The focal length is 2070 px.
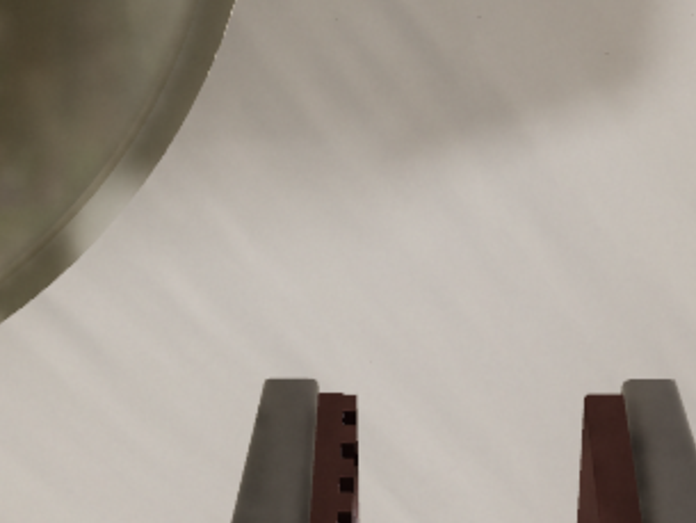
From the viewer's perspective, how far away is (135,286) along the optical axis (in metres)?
0.24

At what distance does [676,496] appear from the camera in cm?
14.7

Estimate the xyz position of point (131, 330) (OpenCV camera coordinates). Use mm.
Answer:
(-25, 8, 240)

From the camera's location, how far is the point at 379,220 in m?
0.25

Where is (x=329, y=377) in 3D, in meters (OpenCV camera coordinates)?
(-0.002, 0.014, 0.256)

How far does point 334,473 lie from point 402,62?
0.10m

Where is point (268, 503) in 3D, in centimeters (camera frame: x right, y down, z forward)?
(-0.6, 1.7, 14.7)

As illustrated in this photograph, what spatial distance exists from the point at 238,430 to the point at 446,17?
0.185ft

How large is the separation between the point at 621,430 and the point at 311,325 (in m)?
0.10

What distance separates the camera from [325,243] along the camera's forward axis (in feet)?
0.81

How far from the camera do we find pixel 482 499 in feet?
0.91

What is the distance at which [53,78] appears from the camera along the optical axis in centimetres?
18.3

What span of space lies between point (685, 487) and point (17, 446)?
11.2 centimetres

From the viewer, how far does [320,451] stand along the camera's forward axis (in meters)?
0.15

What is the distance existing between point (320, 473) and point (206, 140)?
87 mm

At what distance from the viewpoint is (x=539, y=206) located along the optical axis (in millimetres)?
258

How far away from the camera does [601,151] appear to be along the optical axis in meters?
0.26
